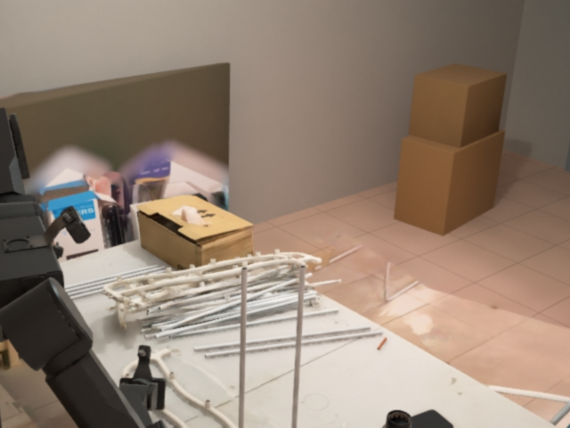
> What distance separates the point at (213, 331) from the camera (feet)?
That's 7.2 ft.
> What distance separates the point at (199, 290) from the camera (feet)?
That's 7.5 ft.
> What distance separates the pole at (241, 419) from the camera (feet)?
That's 5.2 ft.
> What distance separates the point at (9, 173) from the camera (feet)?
That's 5.7 ft.
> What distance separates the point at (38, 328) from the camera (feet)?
That's 4.2 ft.
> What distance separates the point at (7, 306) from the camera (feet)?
That's 4.3 ft.
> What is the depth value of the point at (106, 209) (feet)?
Maybe 11.5 ft.
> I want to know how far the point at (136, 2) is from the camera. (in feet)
Roughly 12.0 ft from the viewpoint.
